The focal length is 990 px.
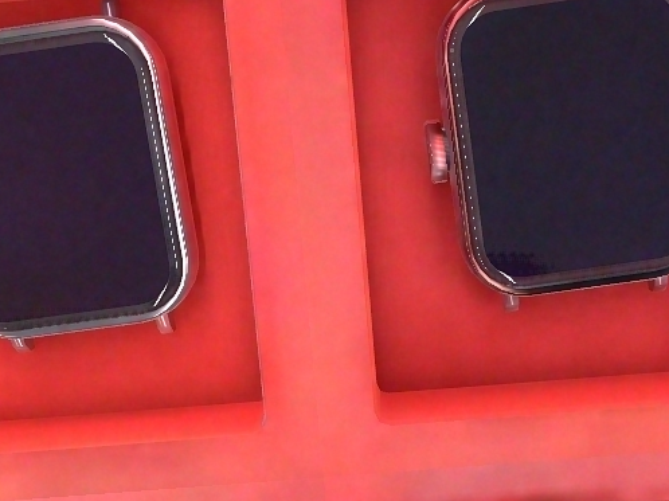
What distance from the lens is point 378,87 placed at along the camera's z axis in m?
0.149

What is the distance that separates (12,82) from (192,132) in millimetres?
27

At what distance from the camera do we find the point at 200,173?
0.152 metres

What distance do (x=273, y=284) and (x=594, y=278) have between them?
1.82 inches

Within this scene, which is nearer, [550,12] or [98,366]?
[550,12]

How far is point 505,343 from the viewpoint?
0.509 feet

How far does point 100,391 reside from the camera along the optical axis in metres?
0.158

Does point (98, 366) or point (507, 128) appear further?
point (98, 366)

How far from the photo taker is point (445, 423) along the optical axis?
14.3 centimetres

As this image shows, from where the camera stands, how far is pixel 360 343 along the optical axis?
0.141 m

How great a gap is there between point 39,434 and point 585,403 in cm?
8.2

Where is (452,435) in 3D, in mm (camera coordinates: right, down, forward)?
(17, 27, 143)

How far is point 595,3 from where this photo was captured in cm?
13.4

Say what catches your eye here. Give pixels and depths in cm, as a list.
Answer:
- smartwatch [589, 98]: 13.6 cm

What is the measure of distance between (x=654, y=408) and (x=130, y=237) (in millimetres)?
79

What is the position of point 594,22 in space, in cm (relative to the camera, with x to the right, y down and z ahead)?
(3.5, -3.1, 13.5)

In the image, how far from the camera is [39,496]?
0.478ft
